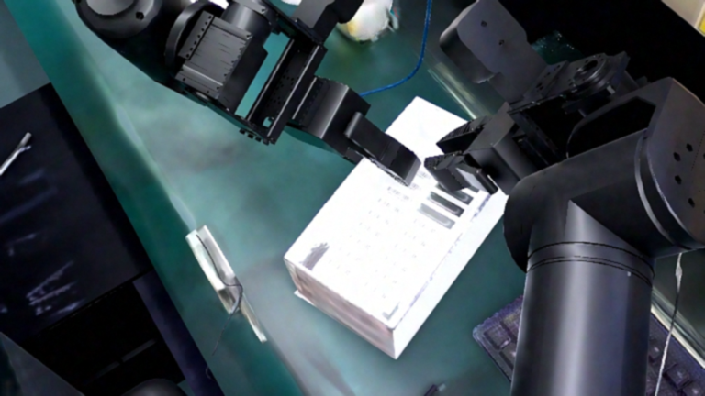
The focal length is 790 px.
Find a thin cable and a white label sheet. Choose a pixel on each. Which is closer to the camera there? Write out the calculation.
Thin cable: pixel (678, 272), depth: about 66.0 cm
White label sheet: pixel (396, 251), depth: about 76.3 cm
Compare the depths: 66.0 < 76.3
Closer: thin cable
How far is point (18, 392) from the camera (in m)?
0.615
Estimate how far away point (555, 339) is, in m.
0.441
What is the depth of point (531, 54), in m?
0.588
